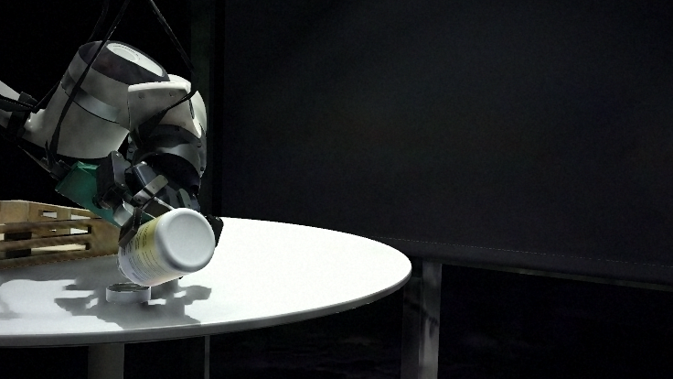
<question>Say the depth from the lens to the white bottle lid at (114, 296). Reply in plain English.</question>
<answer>Maybe 0.525 m.</answer>
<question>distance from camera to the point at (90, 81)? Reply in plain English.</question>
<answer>0.648 m.</answer>
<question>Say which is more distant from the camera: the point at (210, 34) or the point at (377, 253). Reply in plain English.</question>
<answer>My answer is the point at (210, 34).</answer>
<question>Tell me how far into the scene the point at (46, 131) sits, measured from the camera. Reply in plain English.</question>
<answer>About 0.678 m from the camera.</answer>
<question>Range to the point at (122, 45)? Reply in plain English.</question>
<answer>0.695 m.</answer>
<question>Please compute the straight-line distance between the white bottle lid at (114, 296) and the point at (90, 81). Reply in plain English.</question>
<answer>My estimate is 0.263 m.</answer>
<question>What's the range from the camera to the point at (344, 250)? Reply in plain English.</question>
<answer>Approximately 0.918 m.</answer>
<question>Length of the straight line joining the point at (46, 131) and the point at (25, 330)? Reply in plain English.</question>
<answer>roughly 0.319 m</answer>
